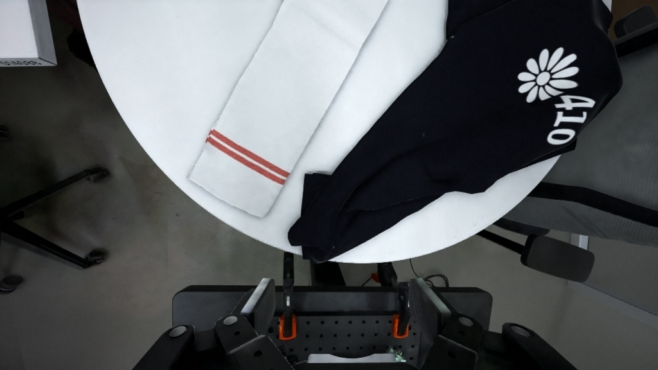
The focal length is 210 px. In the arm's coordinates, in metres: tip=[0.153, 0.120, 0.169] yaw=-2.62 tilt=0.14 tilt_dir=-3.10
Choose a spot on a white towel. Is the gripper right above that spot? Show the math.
White towel: at (239, 155)
Spot straight below the gripper: (319, 215)
Gap right in the image ≈ -0.128 m
Gap up in the image ≈ 0.097 m
Image right, in the arm's axes = (cos(yaw), sin(yaw)) = (cos(-2.62), sin(-2.62)) = (-0.867, -0.498)
Image up, in the arm's axes = (-sin(yaw), cos(yaw)) = (0.498, -0.867)
Move = gap right × image right + gap up × image up = -0.128 × (-0.867, -0.498) + 0.097 × (0.498, -0.867) = (0.159, -0.020) m
Goal = tip + move = (0.153, 0.120) + (0.159, -0.020) = (0.312, 0.100) m
Length of the move = √(0.159² + (-0.020)²) = 0.160 m
Lined up (within 0.02 m)? 0.160 ≥ 0.02, so no
